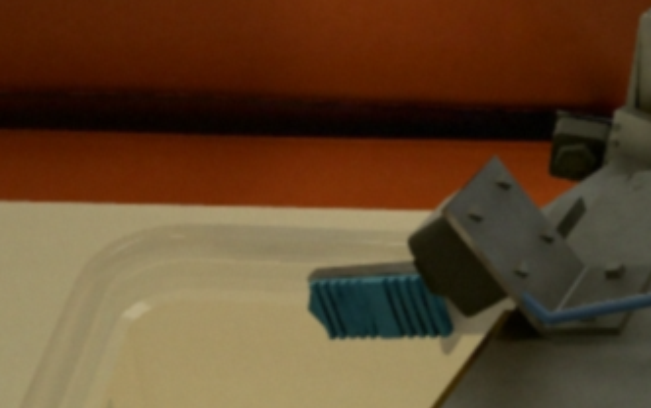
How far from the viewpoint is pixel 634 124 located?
1.546 feet

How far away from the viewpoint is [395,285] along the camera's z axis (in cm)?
33.0

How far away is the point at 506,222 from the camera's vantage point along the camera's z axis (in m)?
0.252

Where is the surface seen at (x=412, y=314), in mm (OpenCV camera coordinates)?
(26, 33, 331)

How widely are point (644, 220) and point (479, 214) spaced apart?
0.058 m

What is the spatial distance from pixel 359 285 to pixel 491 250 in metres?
0.099

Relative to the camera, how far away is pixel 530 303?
241 millimetres

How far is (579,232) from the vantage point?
0.286 m

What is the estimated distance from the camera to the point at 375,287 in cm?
33.4

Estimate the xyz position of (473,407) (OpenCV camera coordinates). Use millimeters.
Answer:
(30, 42, 228)

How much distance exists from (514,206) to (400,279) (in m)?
0.078

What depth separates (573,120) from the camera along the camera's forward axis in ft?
1.676

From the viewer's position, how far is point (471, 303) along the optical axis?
0.252 meters

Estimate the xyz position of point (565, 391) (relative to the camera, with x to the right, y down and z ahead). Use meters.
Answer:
(0.048, 0.037, 0.221)

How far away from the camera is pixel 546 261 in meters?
0.254
